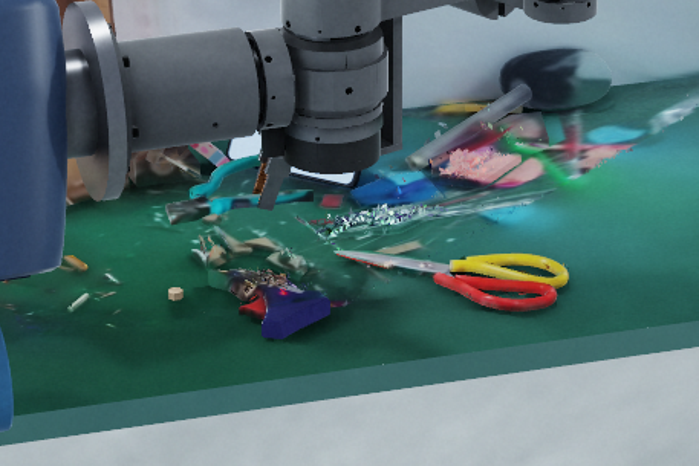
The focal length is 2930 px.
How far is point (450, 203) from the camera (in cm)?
316.8
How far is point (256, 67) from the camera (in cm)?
243.8
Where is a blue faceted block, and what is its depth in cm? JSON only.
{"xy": [412, 190], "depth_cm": 319.1}
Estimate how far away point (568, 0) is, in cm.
257.1
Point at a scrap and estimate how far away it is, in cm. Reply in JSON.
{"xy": [294, 263], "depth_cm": 302.1}
